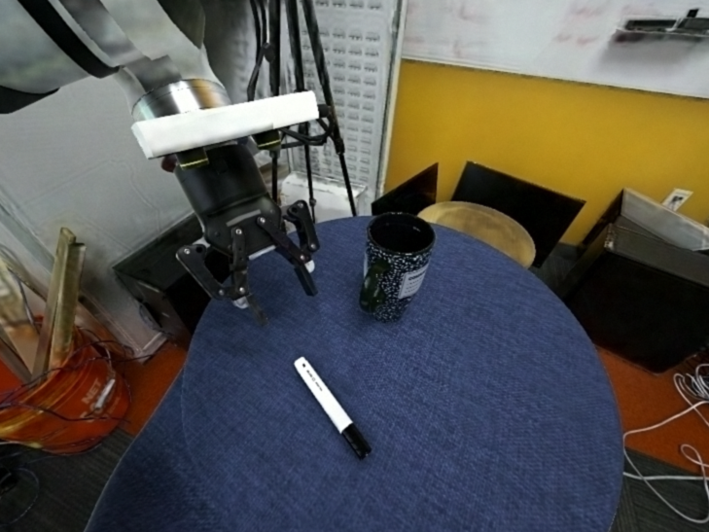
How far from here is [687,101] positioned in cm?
112.1

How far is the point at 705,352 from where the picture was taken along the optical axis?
1.298m

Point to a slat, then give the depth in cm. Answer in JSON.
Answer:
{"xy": [60, 332], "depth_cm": 74.8}

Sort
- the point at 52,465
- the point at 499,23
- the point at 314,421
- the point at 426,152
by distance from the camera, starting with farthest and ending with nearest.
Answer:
the point at 426,152 → the point at 499,23 → the point at 52,465 → the point at 314,421

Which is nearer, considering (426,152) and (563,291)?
(563,291)

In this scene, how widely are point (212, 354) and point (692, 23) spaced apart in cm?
166.9

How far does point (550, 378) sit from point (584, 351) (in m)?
0.085

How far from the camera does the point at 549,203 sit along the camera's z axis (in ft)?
4.241

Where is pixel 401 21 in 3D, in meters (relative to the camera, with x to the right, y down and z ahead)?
(0.174, -0.905, 1.093)

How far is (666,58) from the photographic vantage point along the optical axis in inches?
42.02

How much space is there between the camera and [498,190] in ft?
4.550

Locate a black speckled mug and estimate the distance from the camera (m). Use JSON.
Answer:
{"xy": [403, 250], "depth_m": 0.435}

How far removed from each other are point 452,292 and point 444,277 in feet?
0.116

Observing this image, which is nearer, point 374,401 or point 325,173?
point 374,401

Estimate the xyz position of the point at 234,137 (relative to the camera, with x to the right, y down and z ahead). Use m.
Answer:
(-0.088, -0.094, 0.215)

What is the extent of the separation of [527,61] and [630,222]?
2.758 ft

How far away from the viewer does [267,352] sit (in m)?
0.411

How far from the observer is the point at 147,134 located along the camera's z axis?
0.594 ft

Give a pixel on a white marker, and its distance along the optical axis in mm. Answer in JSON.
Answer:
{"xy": [312, 384], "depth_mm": 364}

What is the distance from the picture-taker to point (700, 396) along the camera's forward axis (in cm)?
112.4
